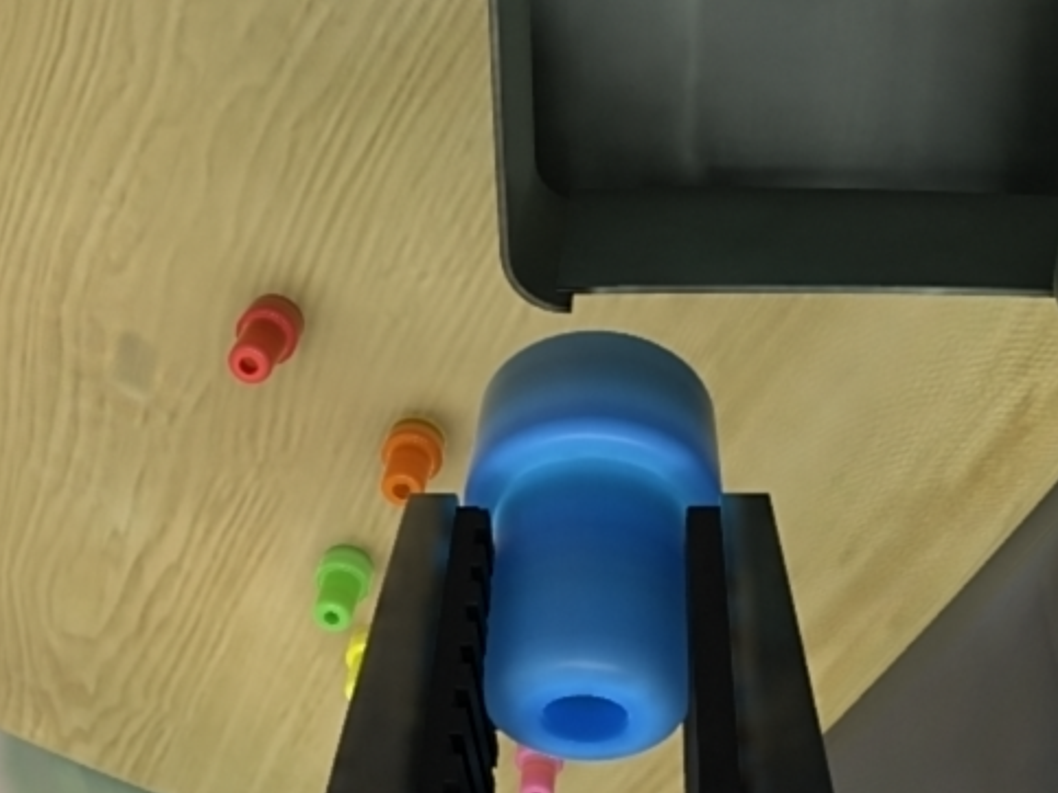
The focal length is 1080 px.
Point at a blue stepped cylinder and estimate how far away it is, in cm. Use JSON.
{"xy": [588, 430], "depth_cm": 9.8}
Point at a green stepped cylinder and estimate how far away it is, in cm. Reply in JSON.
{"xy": [336, 592], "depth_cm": 46.9}
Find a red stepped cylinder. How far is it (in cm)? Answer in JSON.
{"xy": [279, 316], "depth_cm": 40.8}
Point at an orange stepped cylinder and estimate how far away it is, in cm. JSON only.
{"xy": [401, 447], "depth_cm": 43.7}
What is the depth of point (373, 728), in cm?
7.7
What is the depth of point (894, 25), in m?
0.219
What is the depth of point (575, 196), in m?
0.237
